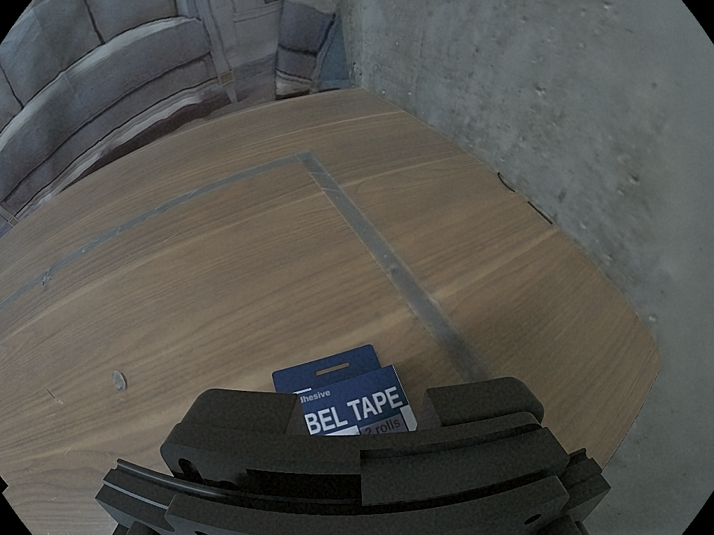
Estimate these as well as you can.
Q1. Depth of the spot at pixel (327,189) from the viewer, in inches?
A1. 12.8 inches

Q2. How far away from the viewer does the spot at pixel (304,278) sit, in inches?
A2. 9.8 inches

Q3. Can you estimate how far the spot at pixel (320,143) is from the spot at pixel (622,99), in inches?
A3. 15.3 inches

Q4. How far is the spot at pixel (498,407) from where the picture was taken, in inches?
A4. 1.5 inches

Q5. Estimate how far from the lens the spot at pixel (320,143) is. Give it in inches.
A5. 15.5 inches

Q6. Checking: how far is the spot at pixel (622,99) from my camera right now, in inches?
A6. 6.4 inches

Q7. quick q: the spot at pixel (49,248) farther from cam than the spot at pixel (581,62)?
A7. yep

